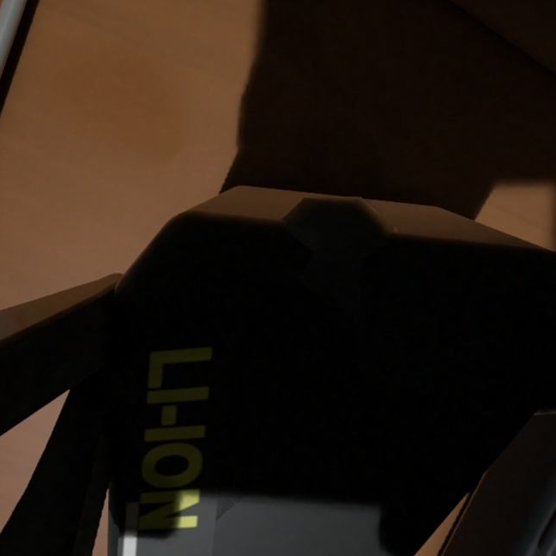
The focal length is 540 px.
From the point at (218, 465) to the battery pack located at (358, 333) it is 28 millimeters.
The camera's distance to the battery pack located at (358, 333) comes out to 73 millimeters.
The distance of the point at (364, 353) from the point at (235, 427) is about 21 millimeters.
In this photo, of the point at (39, 480) and the point at (408, 29), the one closer to the camera is the point at (39, 480).
Straight-line distance, the point at (408, 29) to the point at (39, 480): 135 millimeters.
Relative to the camera, the point at (364, 353) sits at a depth of 73 millimeters.
